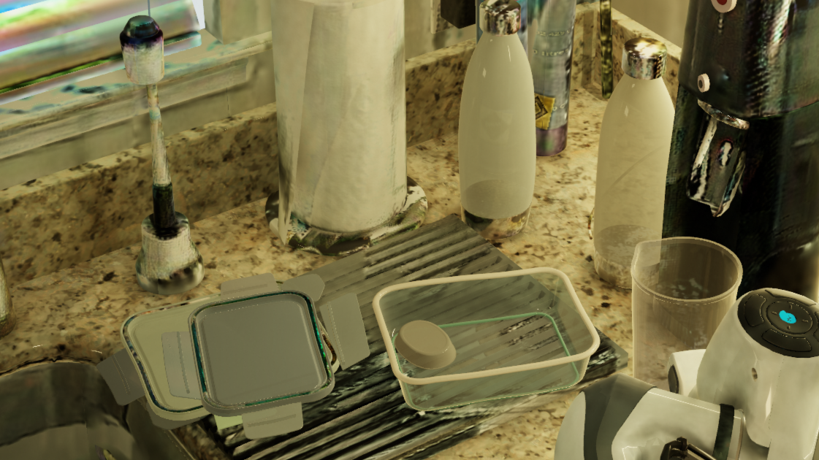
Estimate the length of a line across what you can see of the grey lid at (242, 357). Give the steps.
Physical span: about 15.9 cm
Opposite edges: (165, 365), (326, 349)
Span in pixels = sqrt((326 - 165)^2 + (365 - 349)^2) = 162 px
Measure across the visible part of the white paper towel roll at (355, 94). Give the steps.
Physical span: about 14.2 cm
Opposite edges: (276, 97), (405, 93)
Span in pixels = sqrt((405 - 276)^2 + (97 - 93)^2) = 129 px
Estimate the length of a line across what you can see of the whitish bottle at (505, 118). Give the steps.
Physical span: about 8.2 cm
Opposite edges: (459, 118), (535, 118)
Span in pixels = 535 - 459 = 76 px
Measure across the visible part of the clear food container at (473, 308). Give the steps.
Physical span: about 20.4 cm
Opposite edges: (387, 352), (589, 319)
Span in pixels = sqrt((589 - 387)^2 + (352 - 319)^2) = 205 px
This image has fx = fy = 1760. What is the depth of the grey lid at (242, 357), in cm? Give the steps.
Distance = focal length * physical span / span in pixels = 1760 * 15.9 / 162 = 172.7 cm
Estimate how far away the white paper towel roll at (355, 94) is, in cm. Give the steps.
Distance = focal length * physical span / span in pixels = 1760 * 14.2 / 129 = 193.7 cm
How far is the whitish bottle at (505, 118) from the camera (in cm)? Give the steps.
Distance = focal length * physical span / span in pixels = 1760 * 8.2 / 76 = 189.9 cm
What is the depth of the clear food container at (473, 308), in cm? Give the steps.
Distance = focal length * physical span / span in pixels = 1760 * 20.4 / 205 = 175.1 cm
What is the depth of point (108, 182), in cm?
190.4
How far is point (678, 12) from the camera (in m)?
2.12
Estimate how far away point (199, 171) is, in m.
1.97
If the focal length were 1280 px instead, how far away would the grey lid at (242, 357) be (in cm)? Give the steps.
Distance = focal length * physical span / span in pixels = 1280 * 15.9 / 162 = 125.6 cm
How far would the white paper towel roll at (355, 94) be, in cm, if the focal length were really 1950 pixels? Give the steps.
Distance = focal length * physical span / span in pixels = 1950 * 14.2 / 129 = 214.7 cm
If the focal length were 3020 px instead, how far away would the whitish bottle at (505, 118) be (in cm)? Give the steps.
Distance = focal length * physical span / span in pixels = 3020 * 8.2 / 76 = 325.8 cm
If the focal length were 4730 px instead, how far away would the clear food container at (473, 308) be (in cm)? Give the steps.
Distance = focal length * physical span / span in pixels = 4730 * 20.4 / 205 = 470.7 cm
